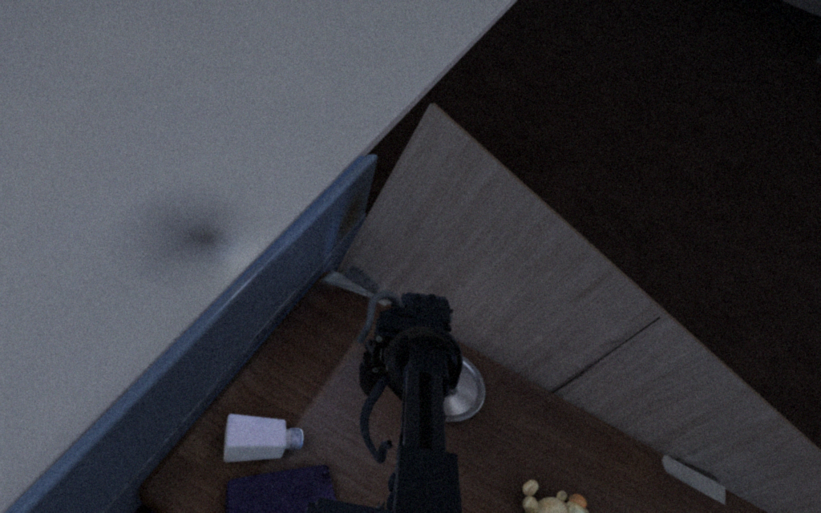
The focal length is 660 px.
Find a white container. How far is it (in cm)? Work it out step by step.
Position in the image: (257, 446)
Endpoints: (224, 438), (302, 438)
Span in pixels = 302 - 224 = 78 px
True span ≈ 7.6 cm
Distance = focal length · true span / span in pixels = 660 · 7.6 / 78 = 64.3 cm
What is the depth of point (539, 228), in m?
0.668
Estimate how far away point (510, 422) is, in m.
0.758
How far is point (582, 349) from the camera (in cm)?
73.9
